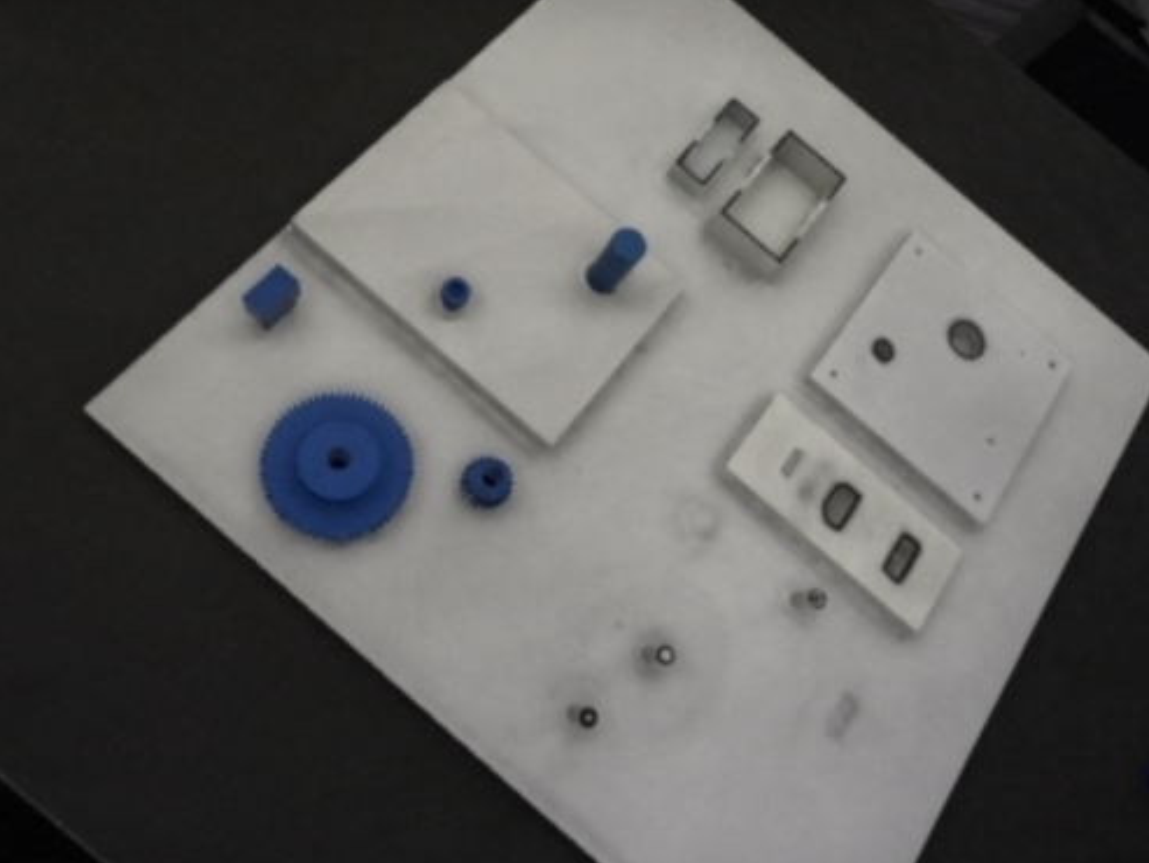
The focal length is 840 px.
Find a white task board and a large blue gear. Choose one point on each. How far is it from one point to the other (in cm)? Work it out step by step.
White task board: at (928, 465), depth ~ 40.1 cm
Large blue gear: at (346, 502), depth ~ 33.5 cm
Difference in the image plane ~ 26.5 cm
Depth difference = 40.1 - 33.5 = 6.6 cm
Total distance = sqrt(difference in the image plane**2 + depth difference**2) = sqrt(26.5**2 + 6.6**2) = 27.3 cm
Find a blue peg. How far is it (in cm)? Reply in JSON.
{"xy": [602, 281], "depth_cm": 37.3}
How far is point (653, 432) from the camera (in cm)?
38.5
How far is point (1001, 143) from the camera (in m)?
0.488
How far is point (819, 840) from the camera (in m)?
0.350
